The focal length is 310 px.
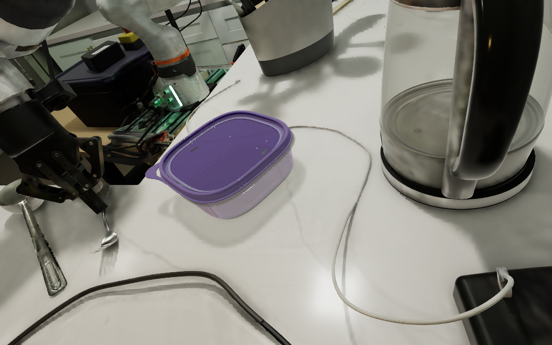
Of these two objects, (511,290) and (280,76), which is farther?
(280,76)

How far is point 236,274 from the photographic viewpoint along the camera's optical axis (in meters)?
0.34

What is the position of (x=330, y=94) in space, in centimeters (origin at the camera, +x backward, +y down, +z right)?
(-56.5, -14.1, 9.9)

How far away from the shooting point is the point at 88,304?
0.37 meters

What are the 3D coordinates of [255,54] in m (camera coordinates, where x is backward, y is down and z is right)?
(-0.664, -0.251, -0.043)

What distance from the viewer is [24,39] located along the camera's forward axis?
411 mm

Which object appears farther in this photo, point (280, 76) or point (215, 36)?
point (215, 36)

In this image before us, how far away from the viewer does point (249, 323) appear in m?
0.30

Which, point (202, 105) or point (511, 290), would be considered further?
point (202, 105)

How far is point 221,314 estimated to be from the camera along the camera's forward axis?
1.026 ft

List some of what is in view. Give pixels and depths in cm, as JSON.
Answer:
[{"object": "purple lid", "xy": [226, 173], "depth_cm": 38.7}, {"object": "metal fork", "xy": [109, 236], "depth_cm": 44.0}, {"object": "purple-lidded plastic container", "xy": [265, 181], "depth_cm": 39.6}, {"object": "white charging cable", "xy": [504, 278], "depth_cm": 21.3}, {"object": "metal utensil", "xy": [50, 262], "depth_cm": 42.9}]

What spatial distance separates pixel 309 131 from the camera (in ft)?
1.64

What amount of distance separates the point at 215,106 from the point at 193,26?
135.5 cm

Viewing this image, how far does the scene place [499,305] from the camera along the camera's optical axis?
0.22 meters

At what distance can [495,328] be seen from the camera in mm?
215

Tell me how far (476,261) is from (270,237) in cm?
20.4

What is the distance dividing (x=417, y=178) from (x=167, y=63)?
34.88 inches

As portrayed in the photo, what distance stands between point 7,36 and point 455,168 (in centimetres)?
53.9
